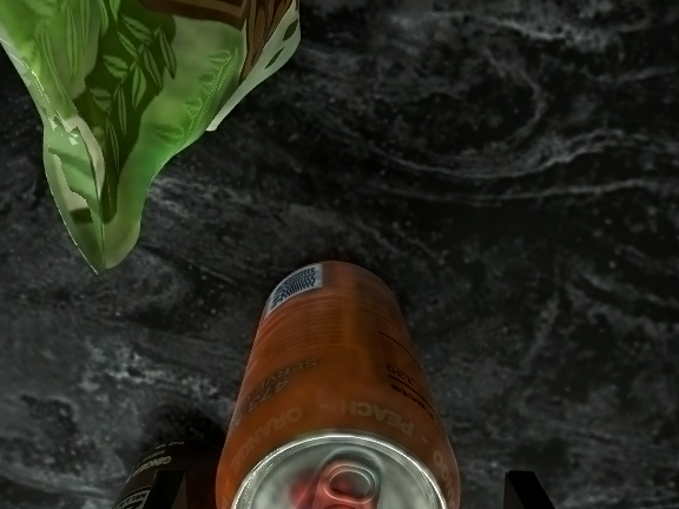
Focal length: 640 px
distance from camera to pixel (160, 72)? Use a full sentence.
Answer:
The camera is separated from pixel (160, 72) by 15.1 centimeters.
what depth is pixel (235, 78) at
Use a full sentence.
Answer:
The z-distance from the camera to pixel (235, 78) is 19.8 centimeters.
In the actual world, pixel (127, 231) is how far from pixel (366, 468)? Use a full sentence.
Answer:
The distance from pixel (127, 231) to pixel (366, 468) is 7.9 centimeters.
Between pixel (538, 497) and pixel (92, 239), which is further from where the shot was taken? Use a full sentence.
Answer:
Out of pixel (92, 239) and pixel (538, 497), the one further from the camera is pixel (538, 497).
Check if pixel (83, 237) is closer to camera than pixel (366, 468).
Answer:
yes
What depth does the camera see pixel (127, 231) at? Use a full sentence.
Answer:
The scene depth at pixel (127, 231) is 13.2 centimeters.
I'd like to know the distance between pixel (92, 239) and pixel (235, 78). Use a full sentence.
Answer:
The Euclidean distance from pixel (92, 239) to pixel (235, 78) measures 9.9 centimeters.
